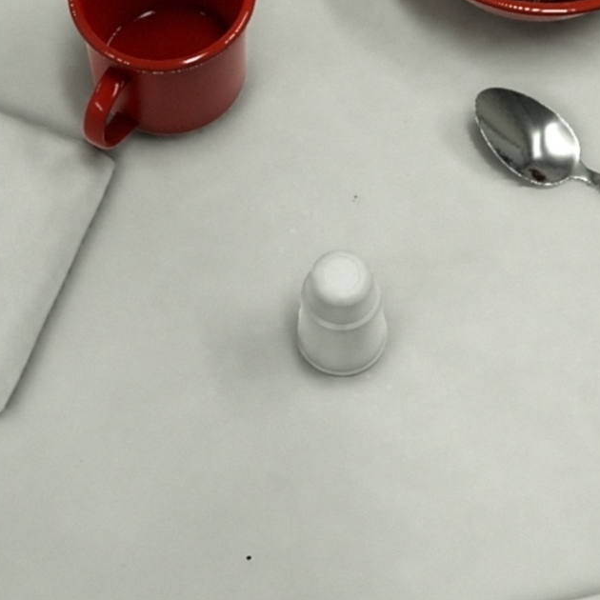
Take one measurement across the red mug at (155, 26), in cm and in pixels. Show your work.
Real size ≈ 8.3 cm
Edges: (81, 35), (251, 15)
Apparent size = √((251 - 81)² + (35 - 15)²) = 171 px
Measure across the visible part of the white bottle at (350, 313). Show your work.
Real size ≈ 3.9 cm
Edges: (299, 313), (382, 313)
Apparent size = 382 - 299 = 83 px
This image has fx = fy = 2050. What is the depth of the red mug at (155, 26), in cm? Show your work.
Distance from the camera = focal length × real size / apparent size = 2050 × 8.3 / 171 = 99.5 cm
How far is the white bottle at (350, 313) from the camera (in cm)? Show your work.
Distance from the camera = focal length × real size / apparent size = 2050 × 3.9 / 83 = 96.3 cm
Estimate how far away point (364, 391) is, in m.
0.983
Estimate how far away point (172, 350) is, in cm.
99.6
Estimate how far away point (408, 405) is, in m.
0.980
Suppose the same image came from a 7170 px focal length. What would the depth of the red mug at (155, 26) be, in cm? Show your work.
Distance from the camera = focal length × real size / apparent size = 7170 × 8.3 / 171 = 348.0 cm
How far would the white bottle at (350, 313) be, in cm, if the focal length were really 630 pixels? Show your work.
Distance from the camera = focal length × real size / apparent size = 630 × 3.9 / 83 = 29.6 cm
